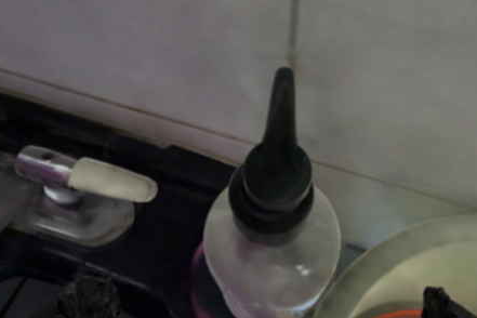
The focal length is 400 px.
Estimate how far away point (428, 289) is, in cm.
9.2
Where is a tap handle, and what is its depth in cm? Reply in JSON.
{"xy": [68, 170], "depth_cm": 23.5}
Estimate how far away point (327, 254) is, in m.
0.17
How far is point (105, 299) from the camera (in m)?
0.09
